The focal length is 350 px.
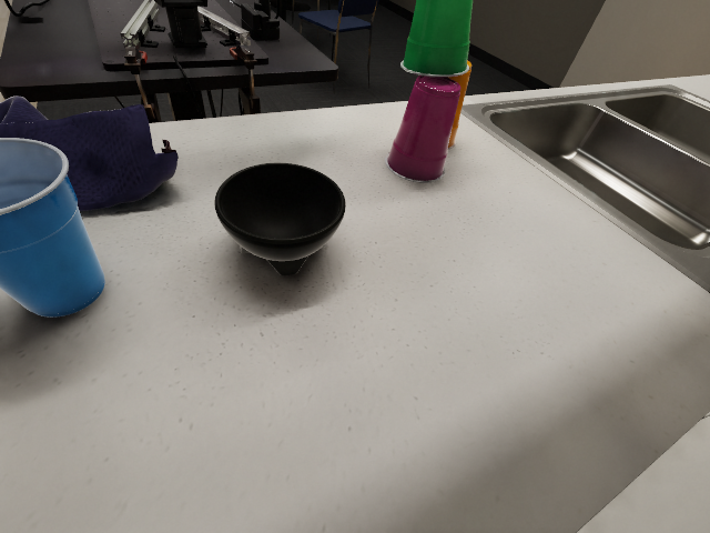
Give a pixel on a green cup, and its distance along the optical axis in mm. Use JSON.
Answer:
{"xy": [430, 29], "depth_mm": 418}

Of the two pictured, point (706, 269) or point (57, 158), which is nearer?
point (57, 158)

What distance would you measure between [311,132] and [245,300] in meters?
0.34

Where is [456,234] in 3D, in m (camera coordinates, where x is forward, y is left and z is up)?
(0.430, -0.125, 0.039)

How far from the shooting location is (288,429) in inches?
10.00

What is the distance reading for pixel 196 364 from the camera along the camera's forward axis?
277 mm

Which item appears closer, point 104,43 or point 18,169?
point 18,169

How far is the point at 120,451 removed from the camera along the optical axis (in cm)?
23.1

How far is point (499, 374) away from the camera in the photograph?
307mm

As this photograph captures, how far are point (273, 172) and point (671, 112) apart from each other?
1.22 m

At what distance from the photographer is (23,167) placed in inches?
10.27

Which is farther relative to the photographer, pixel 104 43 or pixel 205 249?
pixel 104 43

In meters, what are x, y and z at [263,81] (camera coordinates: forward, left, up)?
(0.717, 0.189, 0.380)

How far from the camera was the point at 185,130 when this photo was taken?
51.0 cm

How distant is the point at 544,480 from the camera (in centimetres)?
25.4

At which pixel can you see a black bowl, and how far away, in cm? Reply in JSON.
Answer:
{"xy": [307, 207], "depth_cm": 38.6}

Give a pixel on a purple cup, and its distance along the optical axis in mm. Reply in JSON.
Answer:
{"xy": [417, 146], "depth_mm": 467}

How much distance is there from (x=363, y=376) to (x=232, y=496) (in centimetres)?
12.1

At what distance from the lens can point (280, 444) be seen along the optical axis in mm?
246

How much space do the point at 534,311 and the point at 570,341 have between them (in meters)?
0.04
